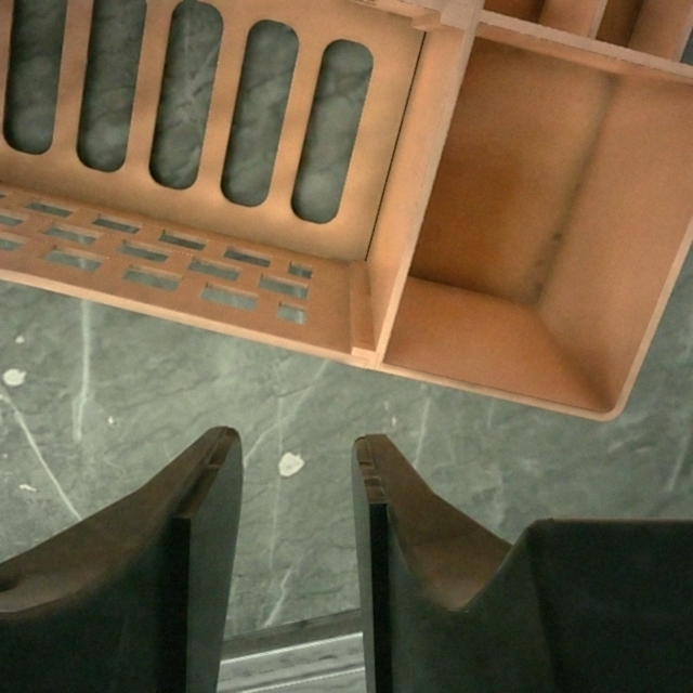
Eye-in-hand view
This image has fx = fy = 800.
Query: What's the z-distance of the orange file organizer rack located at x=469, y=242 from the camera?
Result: 272 mm.
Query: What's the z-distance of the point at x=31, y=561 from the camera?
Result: 81 mm.
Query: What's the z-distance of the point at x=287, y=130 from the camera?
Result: 258 mm.
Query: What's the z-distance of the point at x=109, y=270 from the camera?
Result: 206 mm.
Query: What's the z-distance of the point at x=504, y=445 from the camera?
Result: 305 mm.
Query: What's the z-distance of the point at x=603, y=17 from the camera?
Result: 246 mm.
